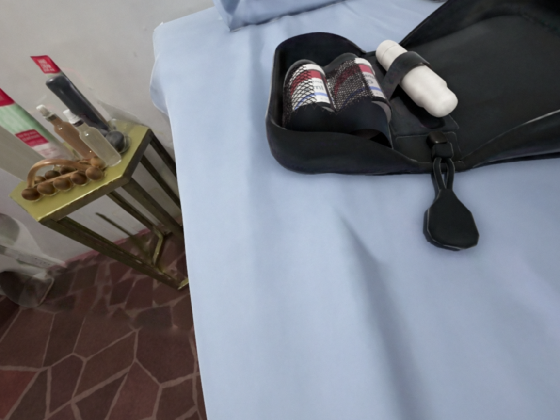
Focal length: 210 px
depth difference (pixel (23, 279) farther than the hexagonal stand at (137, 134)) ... 0.35 m
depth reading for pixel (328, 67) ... 0.14 m
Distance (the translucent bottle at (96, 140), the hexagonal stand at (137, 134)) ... 0.13 m
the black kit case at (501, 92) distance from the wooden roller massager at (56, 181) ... 0.70 m
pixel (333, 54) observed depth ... 0.19 m
